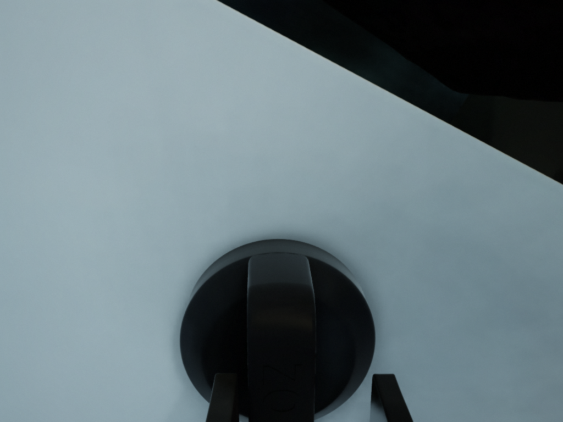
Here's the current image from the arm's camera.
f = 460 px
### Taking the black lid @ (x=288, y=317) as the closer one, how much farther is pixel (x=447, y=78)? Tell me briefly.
8.6 in more distance.

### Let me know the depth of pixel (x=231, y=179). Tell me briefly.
6.8 in from the camera.

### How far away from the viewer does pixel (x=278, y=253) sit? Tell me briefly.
Estimated at 6.5 in.

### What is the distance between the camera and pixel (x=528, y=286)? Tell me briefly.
About 7.5 in.

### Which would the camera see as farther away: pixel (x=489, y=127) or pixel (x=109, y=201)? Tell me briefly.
Pixel (x=489, y=127), by depth.

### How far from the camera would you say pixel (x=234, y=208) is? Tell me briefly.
About 7.0 in.

